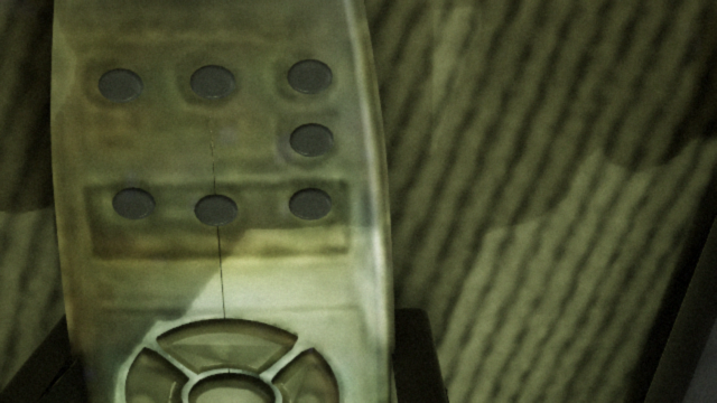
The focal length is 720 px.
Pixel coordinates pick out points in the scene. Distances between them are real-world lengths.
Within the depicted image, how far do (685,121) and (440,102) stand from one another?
41 millimetres

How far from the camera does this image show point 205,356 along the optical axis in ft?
0.32

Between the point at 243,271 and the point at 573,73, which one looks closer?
the point at 243,271

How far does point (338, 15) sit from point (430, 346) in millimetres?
48

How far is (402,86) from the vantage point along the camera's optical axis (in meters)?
0.12

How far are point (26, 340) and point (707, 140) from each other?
122 millimetres

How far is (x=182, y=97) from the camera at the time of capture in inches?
3.50

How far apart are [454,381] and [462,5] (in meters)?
0.07

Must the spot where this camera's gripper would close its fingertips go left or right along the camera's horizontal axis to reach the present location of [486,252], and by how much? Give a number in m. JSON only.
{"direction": "right", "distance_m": 0.040}

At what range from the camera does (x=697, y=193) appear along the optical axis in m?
0.12

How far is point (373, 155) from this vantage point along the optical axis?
0.300 ft

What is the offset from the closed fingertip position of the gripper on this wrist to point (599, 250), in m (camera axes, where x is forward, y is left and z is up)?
(0.004, -0.060, 0.017)

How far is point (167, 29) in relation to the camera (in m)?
0.09

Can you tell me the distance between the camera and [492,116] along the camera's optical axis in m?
0.12

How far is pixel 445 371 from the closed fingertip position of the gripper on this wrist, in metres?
0.03

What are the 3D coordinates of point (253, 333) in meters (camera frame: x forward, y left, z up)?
(0.097, 0.014, -0.018)

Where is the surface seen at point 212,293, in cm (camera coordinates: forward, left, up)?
(9.7, 2.0, -1.2)

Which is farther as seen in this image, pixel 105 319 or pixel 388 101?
pixel 388 101

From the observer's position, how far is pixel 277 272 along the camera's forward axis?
9.5 centimetres

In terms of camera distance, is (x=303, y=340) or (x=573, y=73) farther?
(x=573, y=73)

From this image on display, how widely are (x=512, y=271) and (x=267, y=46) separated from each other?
0.06 meters

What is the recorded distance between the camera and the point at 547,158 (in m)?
0.12

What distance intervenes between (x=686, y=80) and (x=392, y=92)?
1.88 inches

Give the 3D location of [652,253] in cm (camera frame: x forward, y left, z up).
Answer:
(12.9, -5.3, -0.9)
